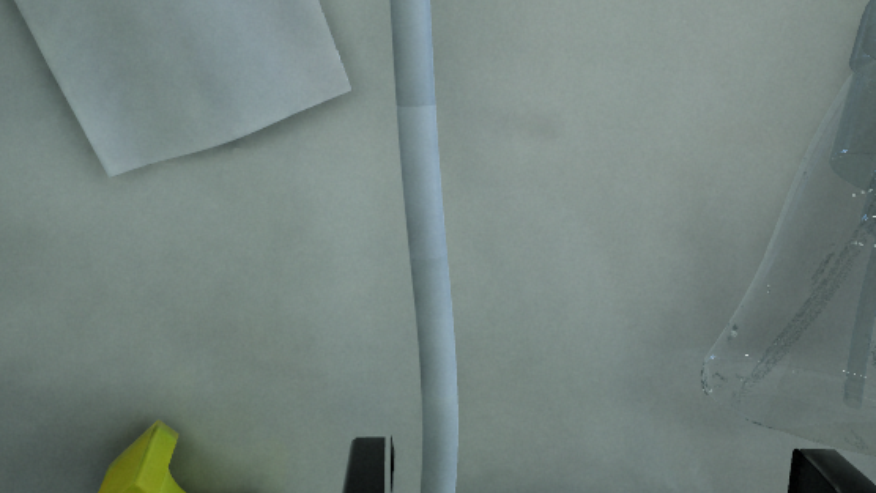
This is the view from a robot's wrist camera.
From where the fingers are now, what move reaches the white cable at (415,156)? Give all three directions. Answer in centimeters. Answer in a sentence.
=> Getting the fingertips onto the white cable at (415,156) requires moving 3.0 cm left, 5.6 cm up and 4.3 cm forward.
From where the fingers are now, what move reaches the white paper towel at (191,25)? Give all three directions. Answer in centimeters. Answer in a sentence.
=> Getting the fingertips onto the white paper towel at (191,25) requires moving 9.4 cm left, 8.8 cm up and 10.2 cm forward.
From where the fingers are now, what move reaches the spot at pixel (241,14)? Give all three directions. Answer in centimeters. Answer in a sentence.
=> Getting the fingertips onto the spot at pixel (241,14) requires moving 7.9 cm left, 9.1 cm up and 10.2 cm forward.
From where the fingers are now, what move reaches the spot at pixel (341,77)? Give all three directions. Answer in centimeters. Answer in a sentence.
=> Getting the fingertips onto the spot at pixel (341,77) requires moving 5.1 cm left, 7.3 cm up and 11.0 cm forward.
